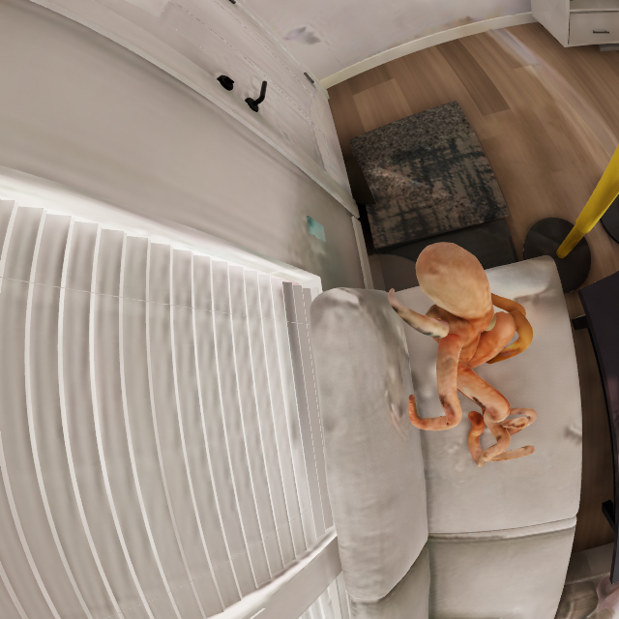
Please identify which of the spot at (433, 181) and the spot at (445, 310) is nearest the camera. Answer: the spot at (445, 310)
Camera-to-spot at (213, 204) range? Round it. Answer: about 67 centimeters
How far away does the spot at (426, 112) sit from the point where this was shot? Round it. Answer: about 144 centimeters
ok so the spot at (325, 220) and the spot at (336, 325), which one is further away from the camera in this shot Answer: the spot at (325, 220)
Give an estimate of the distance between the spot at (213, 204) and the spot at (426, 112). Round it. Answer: about 148 centimeters
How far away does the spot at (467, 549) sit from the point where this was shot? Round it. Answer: about 75 centimeters
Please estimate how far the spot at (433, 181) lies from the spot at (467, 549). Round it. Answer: about 164 centimeters
